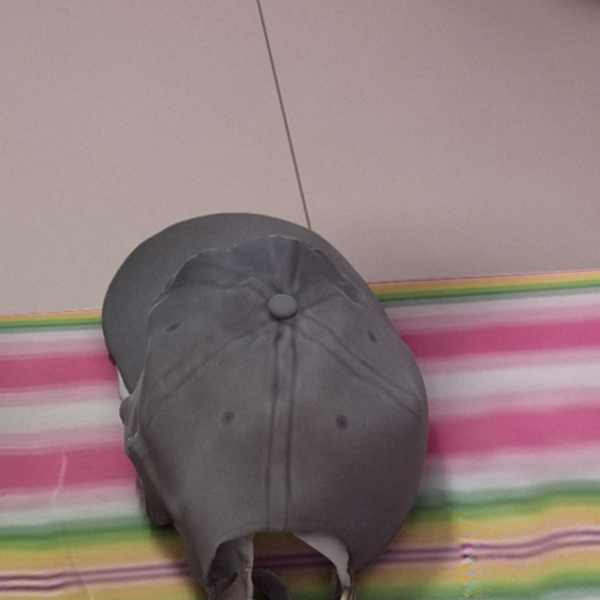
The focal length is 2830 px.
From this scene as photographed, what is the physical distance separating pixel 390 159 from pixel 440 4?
0.735 ft

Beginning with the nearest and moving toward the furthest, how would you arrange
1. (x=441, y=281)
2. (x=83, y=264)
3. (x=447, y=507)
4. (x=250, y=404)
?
(x=250, y=404) < (x=447, y=507) < (x=441, y=281) < (x=83, y=264)

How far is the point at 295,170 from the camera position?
240.1 cm

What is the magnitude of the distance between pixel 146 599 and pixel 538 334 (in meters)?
0.292

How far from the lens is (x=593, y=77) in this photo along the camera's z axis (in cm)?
254.3

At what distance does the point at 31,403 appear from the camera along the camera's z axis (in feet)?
4.906

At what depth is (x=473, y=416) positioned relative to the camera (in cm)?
150.8

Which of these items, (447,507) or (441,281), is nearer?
(447,507)

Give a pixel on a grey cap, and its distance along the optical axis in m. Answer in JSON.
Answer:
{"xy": [281, 326], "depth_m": 1.390}

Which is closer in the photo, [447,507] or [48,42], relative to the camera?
[447,507]

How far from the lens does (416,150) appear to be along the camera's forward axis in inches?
96.09

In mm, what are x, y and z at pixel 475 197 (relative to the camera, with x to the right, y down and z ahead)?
(150, -87, 2408)

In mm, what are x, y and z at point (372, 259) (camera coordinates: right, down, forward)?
(60, -34, 2338)

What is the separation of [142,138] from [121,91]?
0.203ft

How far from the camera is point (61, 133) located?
2394mm

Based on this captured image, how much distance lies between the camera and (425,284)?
1.606 meters

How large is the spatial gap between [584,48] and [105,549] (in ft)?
4.104

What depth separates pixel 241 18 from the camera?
253.3cm
